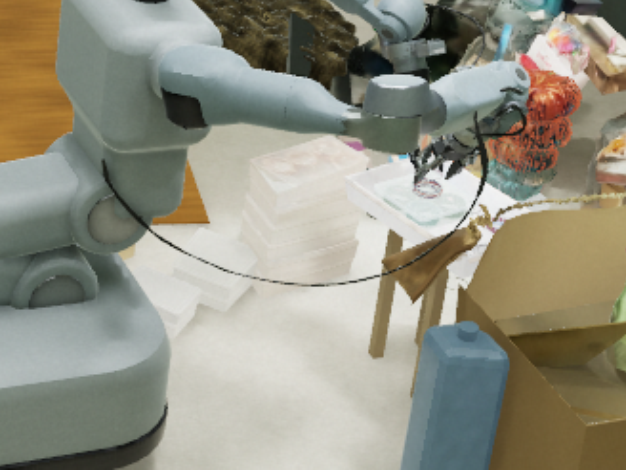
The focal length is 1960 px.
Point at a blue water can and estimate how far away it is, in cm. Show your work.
Position in the image: (476, 373)
Endpoints: (413, 393), (499, 409)
Size in the image = sqrt((499 - 413)^2 + (409 - 393)^2) = 87 px
Real size: about 15.6 cm
Distance = focal length * real size / size in the image = 1960 * 15.6 / 87 = 351.4 cm
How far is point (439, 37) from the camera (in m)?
4.847
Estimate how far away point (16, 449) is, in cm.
321.8
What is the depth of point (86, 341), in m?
3.285
